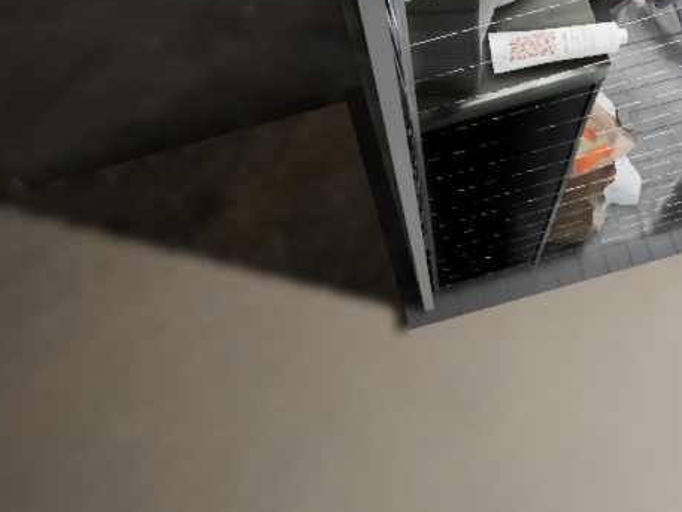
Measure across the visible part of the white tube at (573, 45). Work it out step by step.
Physical size: about 13.6 cm
Edge pixels: (491, 53), (626, 40)
Size in the image = sqrt((626 - 491)^2 + (53 - 40)^2) = 136 px
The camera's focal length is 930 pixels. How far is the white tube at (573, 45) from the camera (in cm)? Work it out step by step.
Depth = focal length * physical size / size in the image = 930 * 13.6 / 136 = 93.0 cm
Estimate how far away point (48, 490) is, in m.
1.818
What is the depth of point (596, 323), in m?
1.873
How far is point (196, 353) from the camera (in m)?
1.876
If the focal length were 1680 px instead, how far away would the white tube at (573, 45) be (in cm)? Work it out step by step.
Depth = focal length * physical size / size in the image = 1680 * 13.6 / 136 = 168.0 cm
